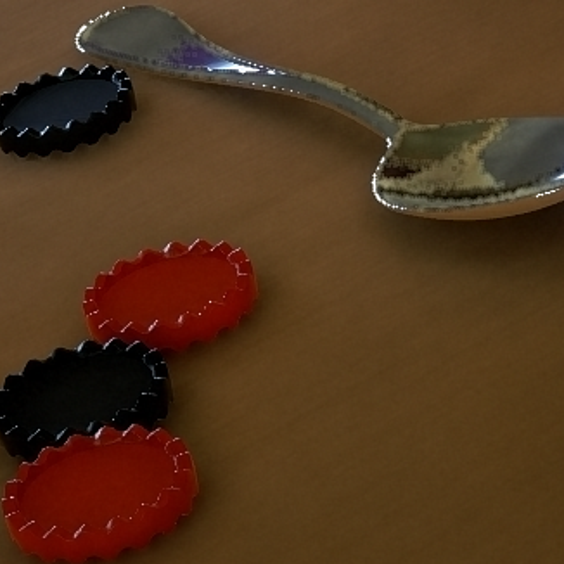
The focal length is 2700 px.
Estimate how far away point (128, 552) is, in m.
0.43
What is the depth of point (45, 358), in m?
0.50
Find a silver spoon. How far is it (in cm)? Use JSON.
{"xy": [492, 173], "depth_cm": 51.3}
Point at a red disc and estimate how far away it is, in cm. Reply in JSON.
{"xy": [83, 507], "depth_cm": 44.1}
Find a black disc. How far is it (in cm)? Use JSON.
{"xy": [120, 393], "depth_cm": 47.1}
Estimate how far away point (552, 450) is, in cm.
43.1
